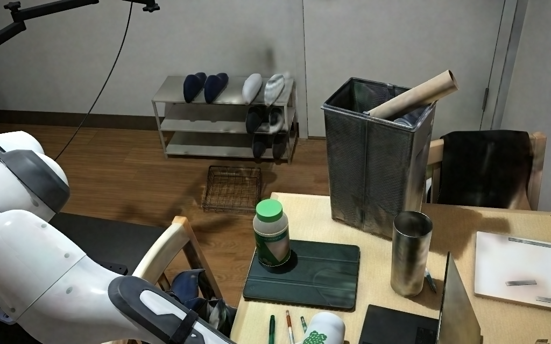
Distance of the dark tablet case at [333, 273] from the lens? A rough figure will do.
Approx. 1.3m.
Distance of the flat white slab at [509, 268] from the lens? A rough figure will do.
Approx. 1.2m.
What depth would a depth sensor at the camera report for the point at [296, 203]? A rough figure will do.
Approx. 1.5m.
